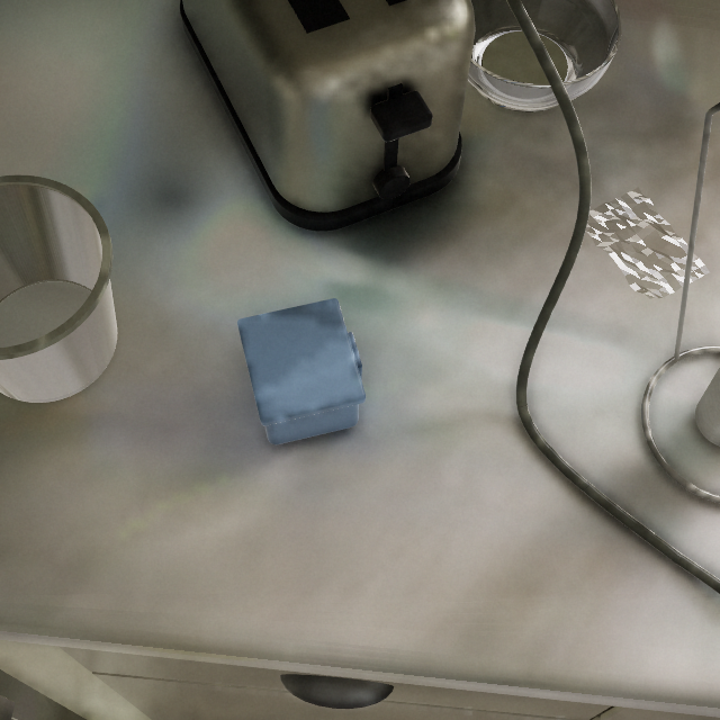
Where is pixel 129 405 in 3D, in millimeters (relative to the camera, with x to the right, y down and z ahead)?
(-161, 32, 713)

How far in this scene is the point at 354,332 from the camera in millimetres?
741

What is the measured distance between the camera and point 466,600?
2.150 feet

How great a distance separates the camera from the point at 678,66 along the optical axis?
859 millimetres

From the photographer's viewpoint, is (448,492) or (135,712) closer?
(448,492)

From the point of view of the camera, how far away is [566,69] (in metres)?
0.846

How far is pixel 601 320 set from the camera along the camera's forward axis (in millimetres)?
749

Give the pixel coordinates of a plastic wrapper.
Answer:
(626,239)

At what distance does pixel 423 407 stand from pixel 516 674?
7.42 inches

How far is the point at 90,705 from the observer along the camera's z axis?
1.104 metres

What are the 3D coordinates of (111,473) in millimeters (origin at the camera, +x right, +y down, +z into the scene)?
(-168, 77, 690)

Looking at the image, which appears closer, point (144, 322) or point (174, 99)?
point (144, 322)

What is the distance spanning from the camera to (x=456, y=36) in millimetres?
661

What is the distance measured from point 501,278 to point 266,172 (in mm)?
196

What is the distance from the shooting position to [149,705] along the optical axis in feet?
3.312

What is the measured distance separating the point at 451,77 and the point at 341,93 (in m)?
0.084

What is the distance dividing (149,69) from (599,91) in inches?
14.74

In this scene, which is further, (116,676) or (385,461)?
(116,676)

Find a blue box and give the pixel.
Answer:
(282,344)

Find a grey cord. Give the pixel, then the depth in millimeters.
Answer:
[572,116], 632 millimeters
